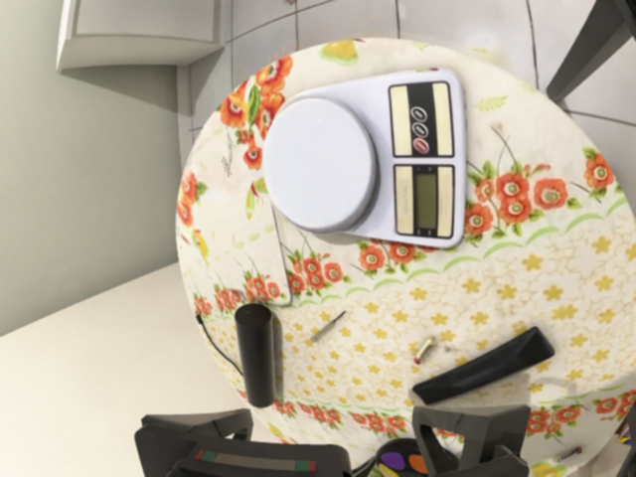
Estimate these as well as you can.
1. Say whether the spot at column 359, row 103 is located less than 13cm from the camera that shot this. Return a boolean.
False
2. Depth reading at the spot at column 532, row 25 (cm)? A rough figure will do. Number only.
52
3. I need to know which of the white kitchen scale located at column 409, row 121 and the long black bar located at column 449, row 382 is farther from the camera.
long black bar
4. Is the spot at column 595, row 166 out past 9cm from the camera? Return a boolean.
True
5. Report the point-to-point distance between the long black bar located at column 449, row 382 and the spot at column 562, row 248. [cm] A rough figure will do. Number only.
19
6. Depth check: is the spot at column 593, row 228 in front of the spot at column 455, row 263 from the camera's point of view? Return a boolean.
True
